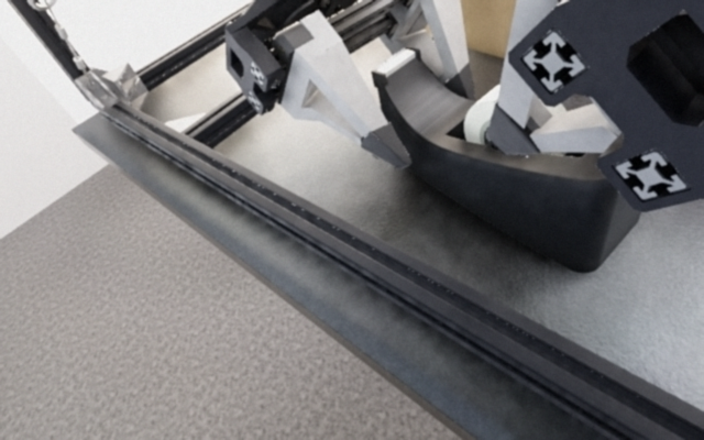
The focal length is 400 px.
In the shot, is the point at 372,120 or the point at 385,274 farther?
the point at 372,120

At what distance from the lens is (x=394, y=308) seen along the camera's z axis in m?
0.209

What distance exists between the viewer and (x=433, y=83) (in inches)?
9.96

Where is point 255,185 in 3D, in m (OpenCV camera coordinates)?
(-0.066, -0.024, 0.279)

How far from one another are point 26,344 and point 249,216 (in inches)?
54.90

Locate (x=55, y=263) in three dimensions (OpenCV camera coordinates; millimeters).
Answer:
(-1079, 158, 1470)

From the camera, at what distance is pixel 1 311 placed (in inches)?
53.88

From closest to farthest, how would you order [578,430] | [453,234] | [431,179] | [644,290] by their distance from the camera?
1. [578,430]
2. [644,290]
3. [453,234]
4. [431,179]

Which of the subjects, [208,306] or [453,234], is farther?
[208,306]

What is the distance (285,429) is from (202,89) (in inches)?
30.35

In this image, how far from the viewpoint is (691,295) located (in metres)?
0.180

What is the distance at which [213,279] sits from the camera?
1241 millimetres

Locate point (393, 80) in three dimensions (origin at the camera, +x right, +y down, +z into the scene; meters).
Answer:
(0.025, -0.084, 0.243)

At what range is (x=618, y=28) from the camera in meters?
0.068

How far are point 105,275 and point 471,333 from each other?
1.494 meters

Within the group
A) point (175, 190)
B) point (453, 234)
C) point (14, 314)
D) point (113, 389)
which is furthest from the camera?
point (14, 314)

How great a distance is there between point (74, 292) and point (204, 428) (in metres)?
0.749

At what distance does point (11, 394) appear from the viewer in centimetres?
113.8

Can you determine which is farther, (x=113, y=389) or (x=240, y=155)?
(x=113, y=389)

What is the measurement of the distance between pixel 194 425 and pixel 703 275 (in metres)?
1.048

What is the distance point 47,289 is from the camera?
4.550 feet

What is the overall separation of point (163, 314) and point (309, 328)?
0.472 m

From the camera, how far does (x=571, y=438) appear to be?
0.511 feet
